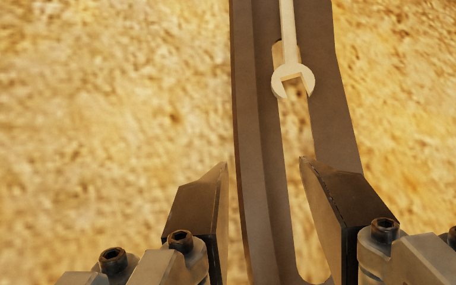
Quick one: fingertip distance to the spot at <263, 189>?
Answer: The spot at <263, 189> is 0.8 inches away.
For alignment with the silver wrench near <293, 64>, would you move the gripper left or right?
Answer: Going by the photo, right.
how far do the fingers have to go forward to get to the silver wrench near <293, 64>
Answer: The silver wrench near <293, 64> is 2.8 inches ahead.
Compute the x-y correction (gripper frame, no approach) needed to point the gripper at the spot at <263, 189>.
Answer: The alignment correction needed for the spot at <263, 189> in the gripper frame is 0.1 inches to the right and 0.6 inches down.
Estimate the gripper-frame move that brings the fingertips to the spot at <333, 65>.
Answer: 1.7 inches to the right, 1.1 inches up and 2.9 inches forward, relative to the hand.
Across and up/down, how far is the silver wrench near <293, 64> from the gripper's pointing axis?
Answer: Aligning the claw with the silver wrench near <293, 64> in gripper coordinates takes 0.8 inches to the right and 1.2 inches up.
